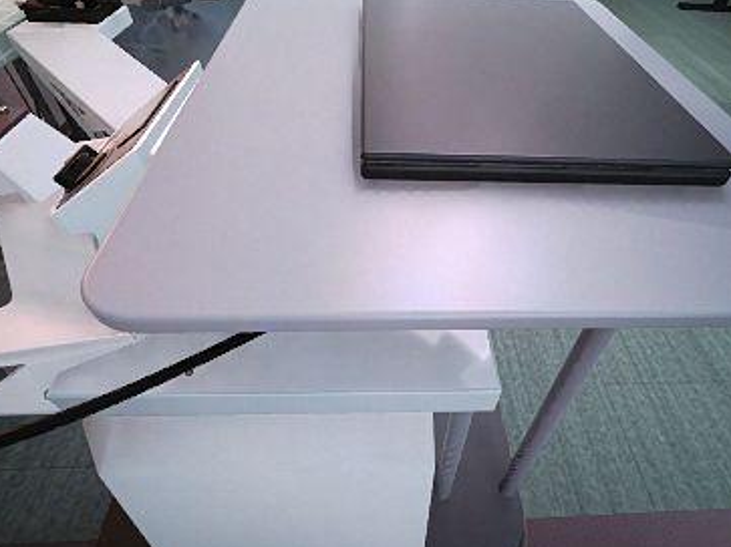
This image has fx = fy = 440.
Q: The laptop computer @ (576, 79) — depth? A rough figure will do. Write numbers in words.
A: Thirty-two centimetres.
Q: The point at (266, 473) — depth? A rough figure will do. Write numbers in words.
A: Forty-two centimetres.
Q: The point at (566, 218) — depth? A rough figure will do. Write numbers in words.
A: Twenty-four centimetres.
Q: The point at (331, 397) — depth? A rough figure will do. Write numbers in words.
A: Thirty-three centimetres.
Q: The point at (43, 254) — depth? A rough figure will do. Write numbers in words.
A: Thirty-eight centimetres.
Q: The point at (379, 123) — depth? A rough figure will do. Write numbers in words.
A: Twenty-seven centimetres.
Q: The point at (359, 23) or the point at (218, 99): which one is nearer the camera?
A: The point at (218, 99).
